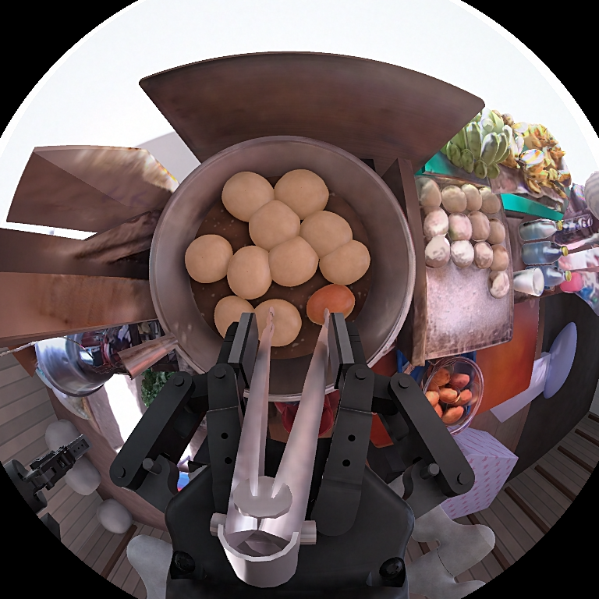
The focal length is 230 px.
how far do I still have to push forward to be even with the brown panel at (x=115, y=173)
Use metres. Number only.

0.16

Give me the range from the camera to the dough ball at (x=306, y=192). Use metres. Number only.

0.31

Hey, is the hand aimed at the dough ball at (x=306, y=192) to within about 0.05 m?

yes

